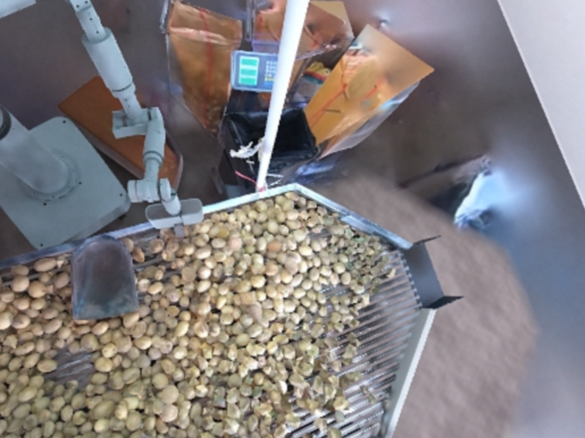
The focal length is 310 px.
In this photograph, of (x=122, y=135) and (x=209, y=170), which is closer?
(x=122, y=135)

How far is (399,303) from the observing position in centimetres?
129.9

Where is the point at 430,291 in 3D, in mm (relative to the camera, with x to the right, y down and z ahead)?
(585, 319, 1393)

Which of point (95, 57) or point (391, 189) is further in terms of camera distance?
point (391, 189)

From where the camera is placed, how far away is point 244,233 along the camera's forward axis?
1126mm

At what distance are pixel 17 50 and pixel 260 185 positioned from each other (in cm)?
198.4

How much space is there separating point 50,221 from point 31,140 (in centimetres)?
44.3

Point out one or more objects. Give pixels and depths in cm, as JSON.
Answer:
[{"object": "brown-orange sack", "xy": [211, 87], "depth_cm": 169.3}, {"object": "metal scoop", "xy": [90, 279], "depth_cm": 89.2}]

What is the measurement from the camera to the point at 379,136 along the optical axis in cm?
257.0

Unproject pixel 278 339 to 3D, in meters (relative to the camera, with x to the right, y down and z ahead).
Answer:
(-0.050, 0.407, 1.014)

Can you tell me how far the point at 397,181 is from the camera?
2533mm

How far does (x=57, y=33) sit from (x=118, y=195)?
1.311 meters

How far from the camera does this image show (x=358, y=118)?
1.602 m

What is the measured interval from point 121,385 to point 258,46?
154.7 cm

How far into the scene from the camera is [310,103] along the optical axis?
4.986 feet

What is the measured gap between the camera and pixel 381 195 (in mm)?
2458

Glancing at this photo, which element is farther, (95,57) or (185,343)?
(185,343)

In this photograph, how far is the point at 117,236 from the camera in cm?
95.0
